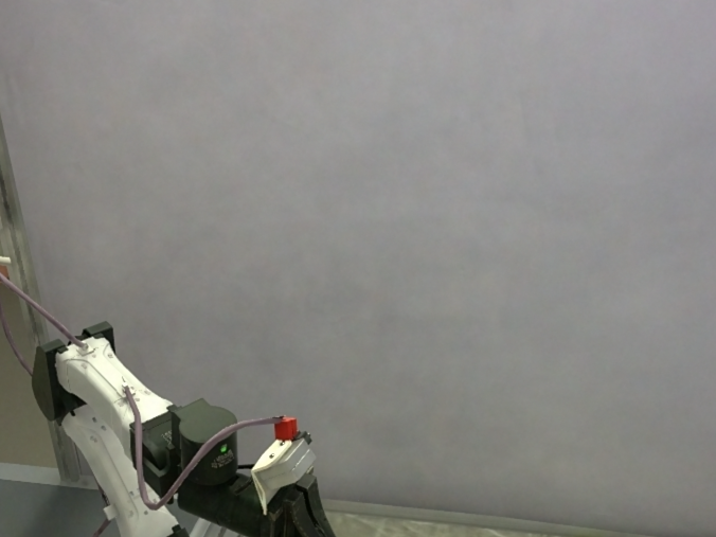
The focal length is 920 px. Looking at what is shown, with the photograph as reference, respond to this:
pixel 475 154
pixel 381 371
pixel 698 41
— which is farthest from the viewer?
pixel 381 371

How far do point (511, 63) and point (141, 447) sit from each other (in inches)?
23.84

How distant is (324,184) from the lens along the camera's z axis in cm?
120.7

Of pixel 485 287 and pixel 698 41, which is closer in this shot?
pixel 698 41

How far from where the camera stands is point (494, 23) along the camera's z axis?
107.6cm

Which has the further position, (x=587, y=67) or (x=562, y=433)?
(x=562, y=433)

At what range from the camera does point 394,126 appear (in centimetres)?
115.4

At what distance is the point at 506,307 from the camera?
4.031ft

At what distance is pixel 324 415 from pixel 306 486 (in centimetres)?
46.4

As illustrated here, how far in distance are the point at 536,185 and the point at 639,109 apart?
0.15 meters

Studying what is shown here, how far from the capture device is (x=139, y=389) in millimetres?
1059

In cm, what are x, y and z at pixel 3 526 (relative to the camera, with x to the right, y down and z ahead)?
(-54.7, 39.9, 141.5)

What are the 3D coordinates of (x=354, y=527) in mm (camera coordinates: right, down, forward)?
(-6, 388, 1378)

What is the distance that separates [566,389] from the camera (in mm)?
1263

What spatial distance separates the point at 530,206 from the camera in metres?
1.16

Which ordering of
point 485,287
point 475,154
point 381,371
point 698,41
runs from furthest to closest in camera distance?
1. point 381,371
2. point 485,287
3. point 475,154
4. point 698,41

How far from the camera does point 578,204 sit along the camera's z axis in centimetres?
114.7

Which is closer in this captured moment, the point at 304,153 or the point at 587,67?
the point at 587,67

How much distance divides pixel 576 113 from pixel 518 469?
53.3 centimetres

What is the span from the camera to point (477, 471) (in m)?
1.36

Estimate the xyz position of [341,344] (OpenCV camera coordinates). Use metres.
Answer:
(-0.023, 0.108, 1.310)

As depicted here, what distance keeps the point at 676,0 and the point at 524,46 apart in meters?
0.17

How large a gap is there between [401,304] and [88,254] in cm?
46.1
